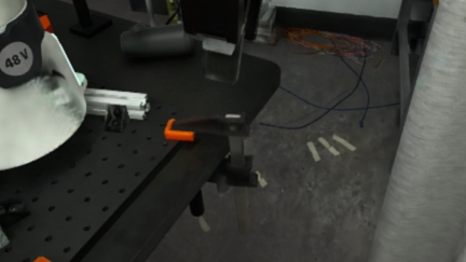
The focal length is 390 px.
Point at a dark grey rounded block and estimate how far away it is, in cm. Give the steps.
Location: (165, 45)
Endpoints: (121, 39), (192, 39)
Size in the image = 192 - 121 = 71 px
True size ≈ 11.4 cm
Depth = focal length · true size / size in the image = 390 · 11.4 / 71 = 62.6 cm
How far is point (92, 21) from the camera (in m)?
0.726
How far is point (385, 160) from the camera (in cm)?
158.0
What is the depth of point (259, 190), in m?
1.474
